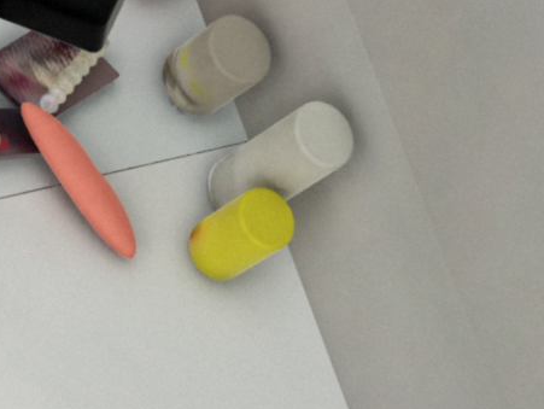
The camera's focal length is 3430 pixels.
Prompt: Along the viewing direction, how far away is the grey-beige pot located at (215,48)?
Response: 1.45 m

Prompt: how far away is the yellow pot located at (221,243) from the camera in this shot
Response: 1.44 m

Prompt: From the camera, how far is pixel (50,94)?
Response: 1.43 m

Prompt: Need depth of pixel (513,290) from the camera.
Response: 1.38 m

Prompt: How much distance separates the camera from pixel (153,114)?
Response: 1.47 m

Prompt: Say the depth of the white bottle located at (290,163).
Response: 1.43 m

Prompt: How far is it from the white bottle located at (290,163) over to the grey-beige pot located at (215,48)?
Response: 0.06 m

Prompt: How long would a straight line from pixel (50,94) to the yellow pot located at (221,243) be?
Response: 0.09 m

